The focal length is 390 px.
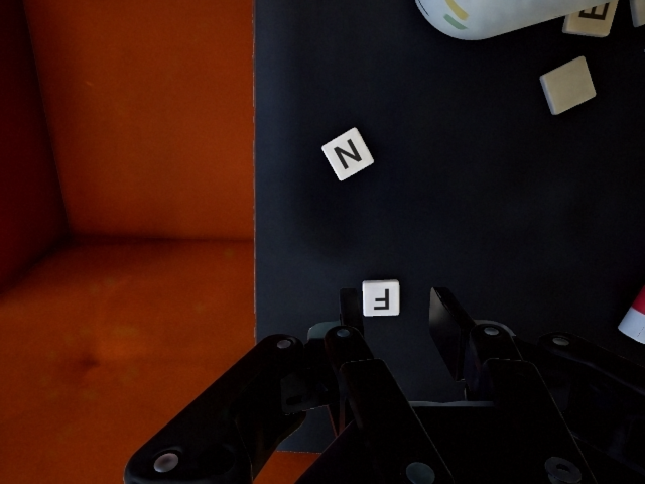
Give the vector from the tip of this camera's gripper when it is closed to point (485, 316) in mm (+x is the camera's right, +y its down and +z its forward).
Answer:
(56, 11, 38)

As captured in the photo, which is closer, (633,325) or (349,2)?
(349,2)

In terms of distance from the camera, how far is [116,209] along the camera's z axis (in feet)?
2.16

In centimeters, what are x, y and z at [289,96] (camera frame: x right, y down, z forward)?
(-1.5, -6.8, 18.3)

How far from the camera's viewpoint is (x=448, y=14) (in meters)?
0.14

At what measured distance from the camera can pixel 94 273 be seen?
58.0 centimetres

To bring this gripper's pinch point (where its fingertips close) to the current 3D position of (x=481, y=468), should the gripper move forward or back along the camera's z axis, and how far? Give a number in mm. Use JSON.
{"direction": "back", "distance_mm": 94}

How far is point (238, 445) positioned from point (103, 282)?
0.57 m

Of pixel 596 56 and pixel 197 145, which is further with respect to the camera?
pixel 197 145

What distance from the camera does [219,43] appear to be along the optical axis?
1.899 feet

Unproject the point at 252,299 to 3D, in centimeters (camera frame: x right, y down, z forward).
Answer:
(-9.6, 8.0, 54.0)

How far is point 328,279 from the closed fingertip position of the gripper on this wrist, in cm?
4.6

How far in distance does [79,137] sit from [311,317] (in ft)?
1.97

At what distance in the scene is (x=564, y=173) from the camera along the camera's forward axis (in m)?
0.19

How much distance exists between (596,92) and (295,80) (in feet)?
0.45

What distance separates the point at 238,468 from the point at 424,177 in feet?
0.50

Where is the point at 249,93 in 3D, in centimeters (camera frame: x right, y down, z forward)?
(-11.1, -22.6, 59.8)

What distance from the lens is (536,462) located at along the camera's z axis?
0.07 meters

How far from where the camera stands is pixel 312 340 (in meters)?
0.13

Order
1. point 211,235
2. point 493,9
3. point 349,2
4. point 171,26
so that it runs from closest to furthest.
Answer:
1. point 493,9
2. point 349,2
3. point 171,26
4. point 211,235

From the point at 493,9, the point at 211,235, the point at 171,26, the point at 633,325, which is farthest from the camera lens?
the point at 211,235

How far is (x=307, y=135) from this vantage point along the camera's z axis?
187 millimetres

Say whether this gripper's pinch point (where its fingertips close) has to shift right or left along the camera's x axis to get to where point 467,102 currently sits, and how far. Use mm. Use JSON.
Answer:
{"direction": "right", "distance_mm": 36}

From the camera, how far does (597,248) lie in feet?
0.65

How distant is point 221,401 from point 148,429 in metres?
0.36

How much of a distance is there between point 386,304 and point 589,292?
104 millimetres
